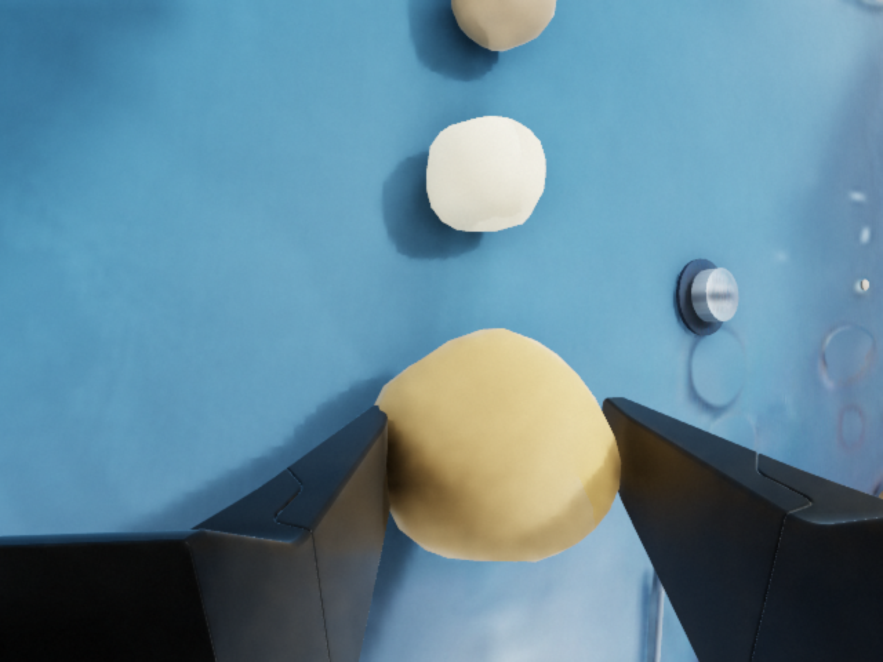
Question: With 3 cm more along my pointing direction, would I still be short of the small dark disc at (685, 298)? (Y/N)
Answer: Y.

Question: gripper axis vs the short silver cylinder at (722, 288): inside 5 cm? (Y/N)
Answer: N.

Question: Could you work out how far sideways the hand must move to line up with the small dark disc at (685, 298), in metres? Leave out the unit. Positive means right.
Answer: 0.082

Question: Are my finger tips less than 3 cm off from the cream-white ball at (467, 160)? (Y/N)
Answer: N.

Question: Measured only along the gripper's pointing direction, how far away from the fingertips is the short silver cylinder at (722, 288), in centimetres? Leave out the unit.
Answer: 8.4

